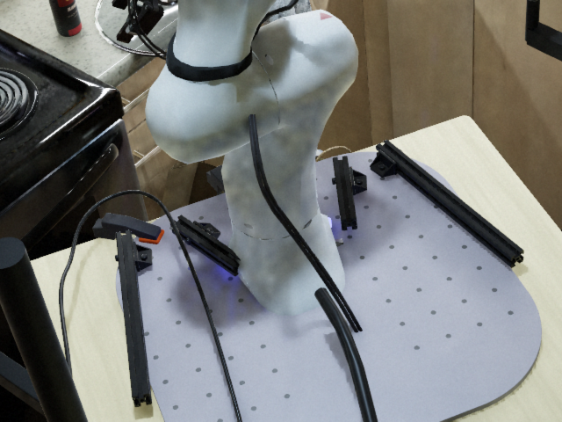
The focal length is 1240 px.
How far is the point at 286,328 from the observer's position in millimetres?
1482

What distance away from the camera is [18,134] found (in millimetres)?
1826

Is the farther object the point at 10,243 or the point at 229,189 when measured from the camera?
the point at 229,189

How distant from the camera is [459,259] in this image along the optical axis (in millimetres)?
1530

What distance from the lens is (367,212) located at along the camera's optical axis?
160.8 cm

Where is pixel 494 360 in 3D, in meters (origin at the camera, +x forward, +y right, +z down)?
(1.411, 0.243, 0.170)

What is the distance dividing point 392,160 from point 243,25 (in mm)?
417

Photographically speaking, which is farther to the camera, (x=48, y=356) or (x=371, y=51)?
(x=371, y=51)

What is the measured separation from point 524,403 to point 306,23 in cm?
48.5

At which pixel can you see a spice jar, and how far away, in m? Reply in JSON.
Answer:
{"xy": [70, 23], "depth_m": 2.042}

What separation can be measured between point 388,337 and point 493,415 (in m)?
0.159

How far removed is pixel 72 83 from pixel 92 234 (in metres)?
0.243

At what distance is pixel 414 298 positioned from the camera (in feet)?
4.898

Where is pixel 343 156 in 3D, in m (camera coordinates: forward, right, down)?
(1.651, 0.083, -0.072)

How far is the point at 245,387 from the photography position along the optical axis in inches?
56.11

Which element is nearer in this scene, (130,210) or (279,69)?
(279,69)

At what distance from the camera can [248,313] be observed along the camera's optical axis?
1.506m

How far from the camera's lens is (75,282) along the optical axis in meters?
1.588
